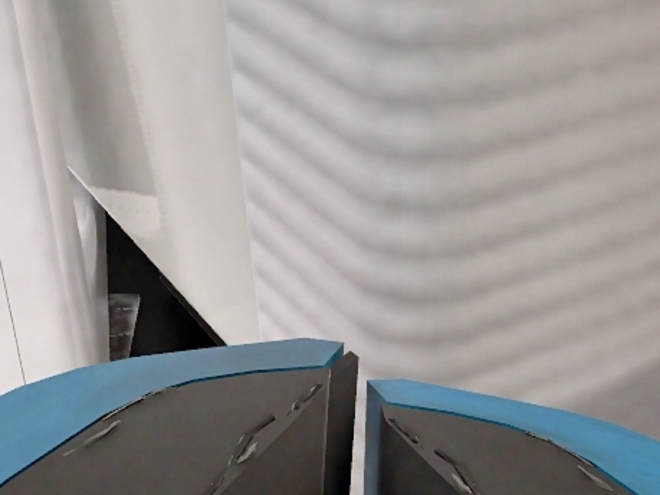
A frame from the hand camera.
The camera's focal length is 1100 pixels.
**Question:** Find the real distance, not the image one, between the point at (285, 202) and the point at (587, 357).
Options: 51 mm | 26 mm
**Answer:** 51 mm

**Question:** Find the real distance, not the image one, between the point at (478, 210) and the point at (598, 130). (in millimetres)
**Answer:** 19 mm

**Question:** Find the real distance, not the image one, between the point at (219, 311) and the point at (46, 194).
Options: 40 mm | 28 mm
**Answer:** 40 mm

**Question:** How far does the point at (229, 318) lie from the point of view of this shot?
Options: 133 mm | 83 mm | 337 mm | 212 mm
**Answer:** 212 mm

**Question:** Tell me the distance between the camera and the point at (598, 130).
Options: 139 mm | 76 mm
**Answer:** 139 mm

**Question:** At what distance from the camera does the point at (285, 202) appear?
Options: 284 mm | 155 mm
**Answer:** 155 mm

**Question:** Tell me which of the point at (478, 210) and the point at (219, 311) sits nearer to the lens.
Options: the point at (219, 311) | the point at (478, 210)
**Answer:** the point at (478, 210)

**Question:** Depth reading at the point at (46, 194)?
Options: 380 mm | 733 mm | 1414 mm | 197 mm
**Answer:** 197 mm

